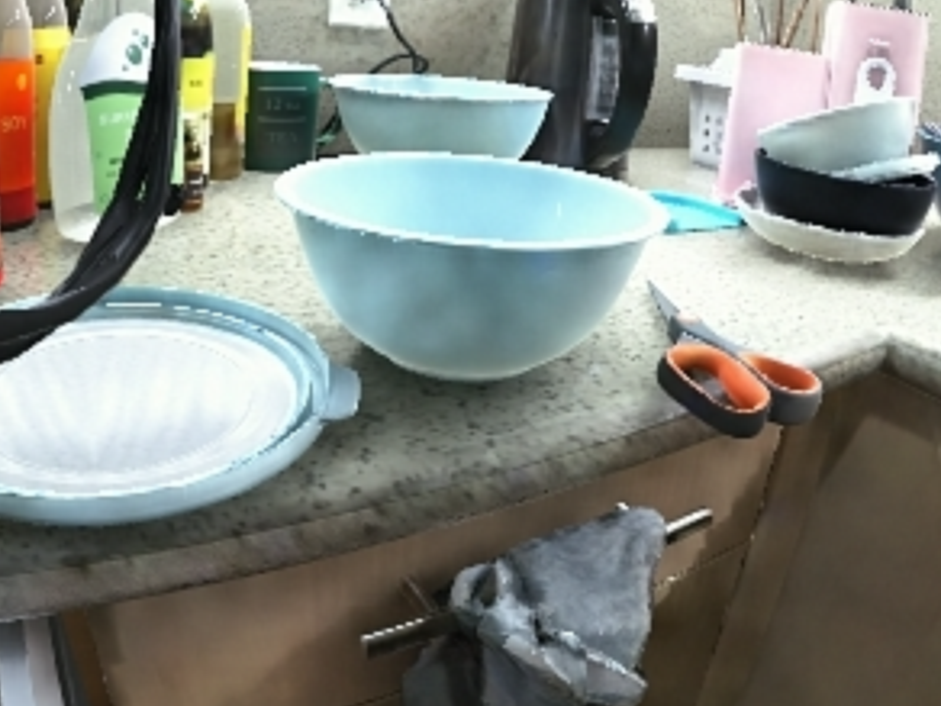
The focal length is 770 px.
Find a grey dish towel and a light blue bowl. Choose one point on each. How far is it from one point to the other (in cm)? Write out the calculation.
Grey dish towel: pixel (562, 601), depth ≈ 31.2 cm
Light blue bowl: pixel (397, 265), depth ≈ 29.3 cm
Gap across the image ≈ 16.2 cm
Depth gap = 31.2 − 29.3 = 1.9 cm
Total distance = √(gap across the image² + depth gap²) = √(16.2² + 1.9²) = 16.3 cm
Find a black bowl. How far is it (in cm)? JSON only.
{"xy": [775, 175], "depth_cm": 60.0}
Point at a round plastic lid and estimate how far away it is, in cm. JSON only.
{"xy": [159, 430], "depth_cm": 27.4}
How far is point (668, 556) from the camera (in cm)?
44.8
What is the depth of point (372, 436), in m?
0.298
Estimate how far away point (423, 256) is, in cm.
28.8
